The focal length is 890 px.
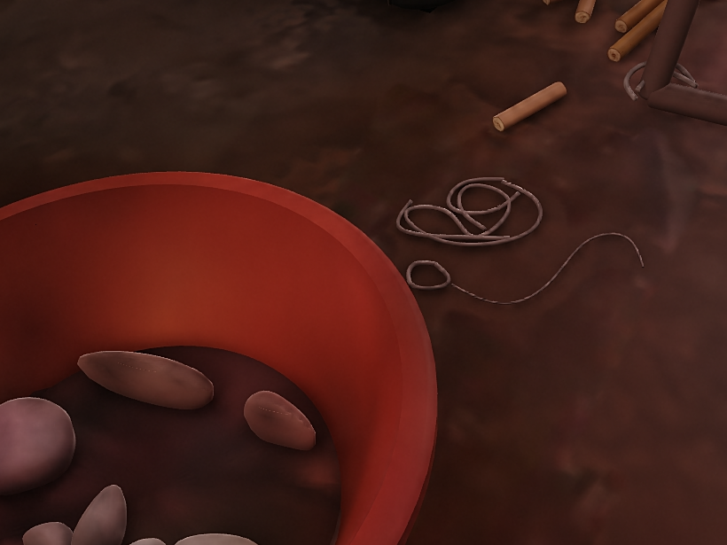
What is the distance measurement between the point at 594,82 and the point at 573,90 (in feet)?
0.056

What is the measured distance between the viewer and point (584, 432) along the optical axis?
42.6cm

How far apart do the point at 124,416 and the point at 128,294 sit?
63 mm

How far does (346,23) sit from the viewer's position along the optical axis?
694 millimetres

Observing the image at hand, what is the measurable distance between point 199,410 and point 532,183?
245mm

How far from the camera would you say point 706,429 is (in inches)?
16.59

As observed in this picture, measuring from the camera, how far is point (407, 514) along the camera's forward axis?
30.6 centimetres

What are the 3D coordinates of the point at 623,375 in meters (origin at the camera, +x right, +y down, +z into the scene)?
(0.129, 0.051, 0.446)

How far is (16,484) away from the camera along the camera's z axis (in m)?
0.411

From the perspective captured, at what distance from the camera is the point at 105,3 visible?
749mm

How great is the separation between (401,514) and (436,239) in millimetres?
238

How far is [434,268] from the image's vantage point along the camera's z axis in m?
0.507

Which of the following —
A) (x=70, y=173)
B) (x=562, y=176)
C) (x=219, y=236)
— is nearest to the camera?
(x=219, y=236)

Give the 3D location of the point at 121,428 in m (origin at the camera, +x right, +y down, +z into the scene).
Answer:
(-0.121, 0.078, 0.442)

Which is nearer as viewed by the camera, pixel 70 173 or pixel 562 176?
pixel 562 176

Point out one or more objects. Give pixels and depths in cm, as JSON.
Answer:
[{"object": "pebble", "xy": [176, 380], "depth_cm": 43.1}, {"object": "cut stick", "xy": [616, 50], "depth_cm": 62.2}, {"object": "twine", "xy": [486, 179], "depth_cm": 55.0}]

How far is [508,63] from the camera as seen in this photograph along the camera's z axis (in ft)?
2.092

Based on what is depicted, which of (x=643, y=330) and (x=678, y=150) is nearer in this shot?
(x=643, y=330)
